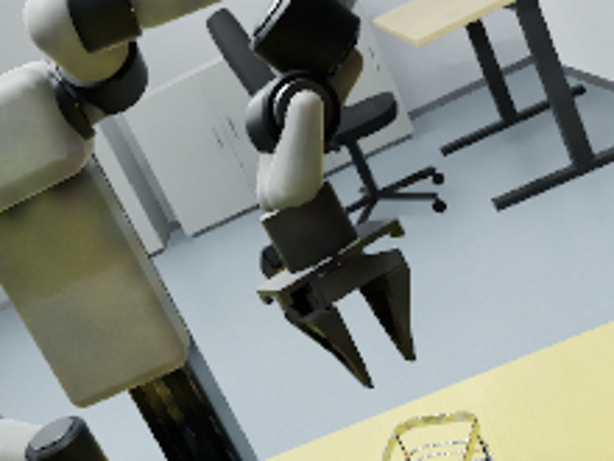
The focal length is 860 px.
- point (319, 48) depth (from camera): 61.0cm
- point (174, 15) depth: 89.2cm
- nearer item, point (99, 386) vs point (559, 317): Point (99, 386)
